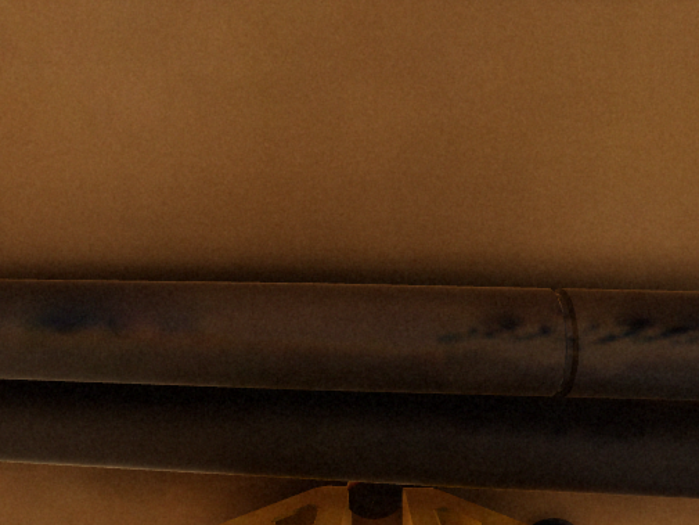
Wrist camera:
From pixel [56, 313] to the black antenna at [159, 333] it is 1.2cm.
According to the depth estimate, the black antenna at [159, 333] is 6.4cm from the camera.
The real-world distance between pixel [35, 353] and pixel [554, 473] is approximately 6.1cm.
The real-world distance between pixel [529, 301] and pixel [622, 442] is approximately 2.2cm.
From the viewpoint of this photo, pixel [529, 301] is 6.5cm away.
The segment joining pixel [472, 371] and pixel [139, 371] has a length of 3.7cm.
